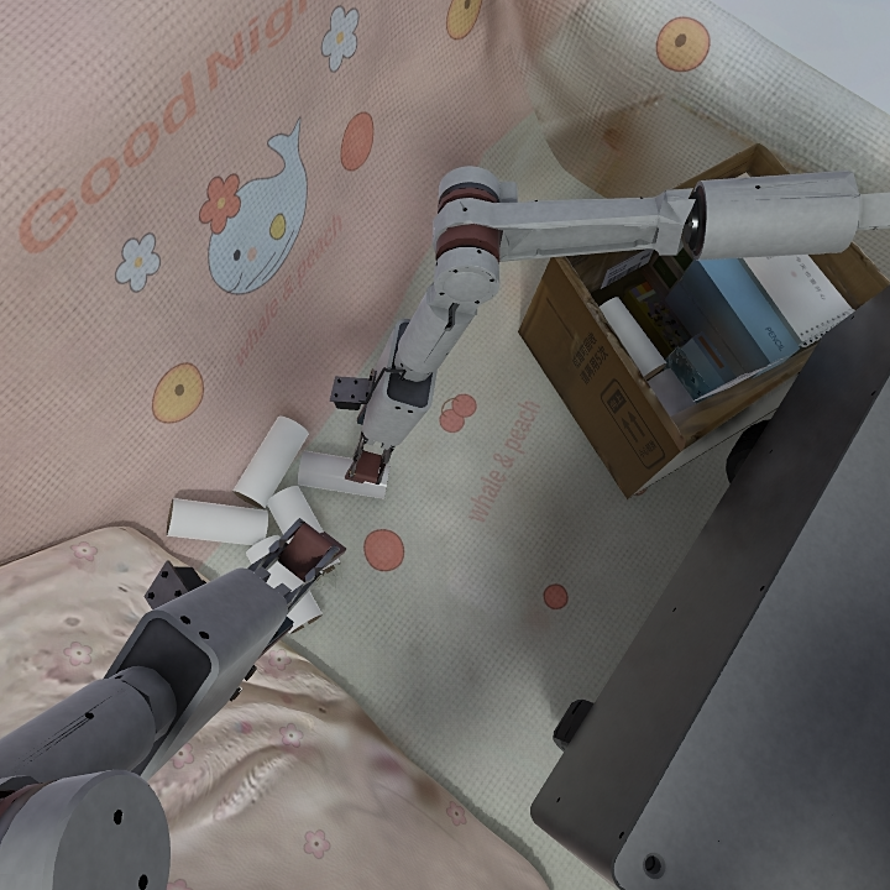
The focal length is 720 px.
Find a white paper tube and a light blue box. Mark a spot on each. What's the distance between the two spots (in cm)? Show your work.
White paper tube: at (273, 467), depth ~ 80.8 cm
Light blue box: at (741, 319), depth ~ 80.4 cm
Difference in the image plane ~ 54.8 cm
Depth difference = 80.8 - 80.4 = 0.4 cm
Distance = sqrt(difference in the image plane**2 + depth difference**2) = sqrt(54.8**2 + 0.4**2) = 54.8 cm
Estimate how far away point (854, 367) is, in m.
0.577
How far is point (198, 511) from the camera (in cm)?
76.8
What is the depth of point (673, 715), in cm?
44.4
